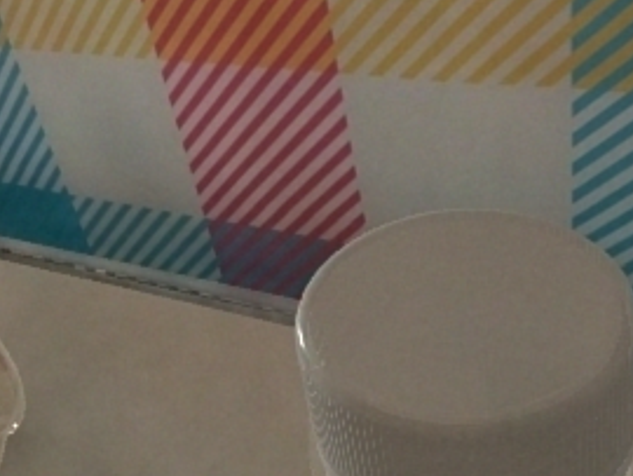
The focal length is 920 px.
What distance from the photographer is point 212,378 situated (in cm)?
33.7

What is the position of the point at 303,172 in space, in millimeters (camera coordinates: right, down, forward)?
(-6, -28, 398)

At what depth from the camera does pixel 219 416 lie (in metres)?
0.321

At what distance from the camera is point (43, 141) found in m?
0.468

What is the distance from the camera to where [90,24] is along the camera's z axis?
0.402 meters

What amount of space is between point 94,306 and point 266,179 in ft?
0.307

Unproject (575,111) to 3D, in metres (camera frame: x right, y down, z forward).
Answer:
(0.089, -0.044, 0.324)

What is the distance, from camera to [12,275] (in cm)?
41.0

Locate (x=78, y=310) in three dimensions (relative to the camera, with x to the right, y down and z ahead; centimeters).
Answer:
(-10.0, 3.0, 38.2)

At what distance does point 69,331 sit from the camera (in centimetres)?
37.1

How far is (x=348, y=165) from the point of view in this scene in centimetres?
38.5

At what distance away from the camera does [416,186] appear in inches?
14.78

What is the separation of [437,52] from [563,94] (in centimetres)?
4.6

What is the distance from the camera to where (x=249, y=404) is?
0.324 meters
